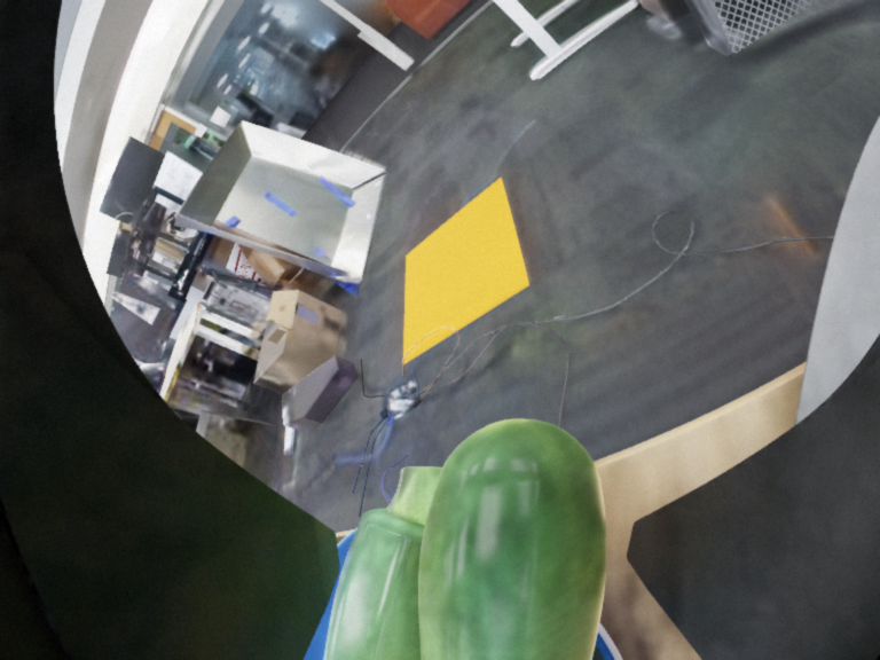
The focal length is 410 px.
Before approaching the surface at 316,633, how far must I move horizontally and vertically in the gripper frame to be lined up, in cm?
The in-plane displacement from the gripper axis to the surface at 316,633 amounts to 8 centimetres to the left and 11 centimetres down.
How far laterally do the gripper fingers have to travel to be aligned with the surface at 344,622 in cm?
Taken left-right from the claw, the surface at 344,622 is located 4 centimetres to the left.
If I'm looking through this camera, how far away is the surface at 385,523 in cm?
The surface at 385,523 is at a depth of 11 centimetres.
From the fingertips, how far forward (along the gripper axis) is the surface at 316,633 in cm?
For the fingertips to be even with the surface at 316,633, the arm must advance 7 centimetres.
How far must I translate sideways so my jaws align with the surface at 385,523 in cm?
To be in line with the surface at 385,523, the fingertips should slide 3 centimetres to the left.
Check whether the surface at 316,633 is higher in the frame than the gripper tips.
No.
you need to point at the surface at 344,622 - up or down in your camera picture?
In my own camera frame, to point at the surface at 344,622 I have to go down.
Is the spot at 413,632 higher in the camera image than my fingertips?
No.
